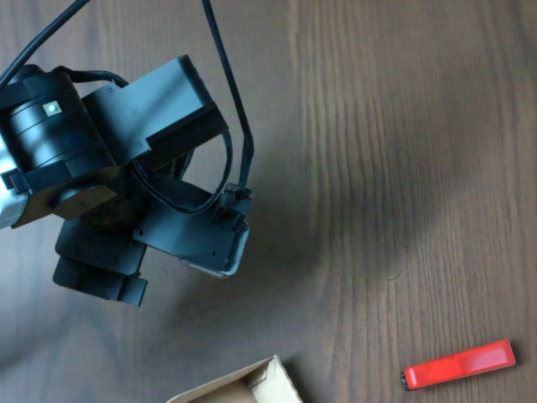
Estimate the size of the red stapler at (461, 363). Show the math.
Actual size ~ 10.2 cm
Endpoints: (401, 380), (511, 351)
Size in the image = sqrt((511 - 401)**2 + (380 - 351)**2) = 114 px
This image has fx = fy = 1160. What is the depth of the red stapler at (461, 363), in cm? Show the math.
Distance = focal length * actual size / size in the image = 1160 * 10.2 / 114 = 103.8 cm
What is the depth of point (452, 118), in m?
1.12
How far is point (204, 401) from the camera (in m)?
0.99
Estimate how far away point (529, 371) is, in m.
1.07
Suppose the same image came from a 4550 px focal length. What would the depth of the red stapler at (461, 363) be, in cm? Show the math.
Distance = focal length * actual size / size in the image = 4550 * 10.2 / 114 = 407.1 cm
